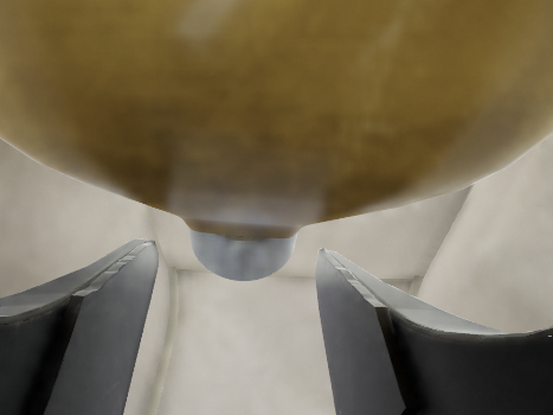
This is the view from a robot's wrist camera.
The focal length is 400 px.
| closest between pixel (x=123, y=295) and pixel (x=537, y=126) | pixel (x=537, y=126) |
| pixel (x=367, y=308) distance from lens | 9.3cm |
| lens-to-pixel (x=505, y=176) distance | 15.0cm |
| farther target (pixel (x=44, y=195), pixel (x=406, y=157)) | pixel (x=44, y=195) |
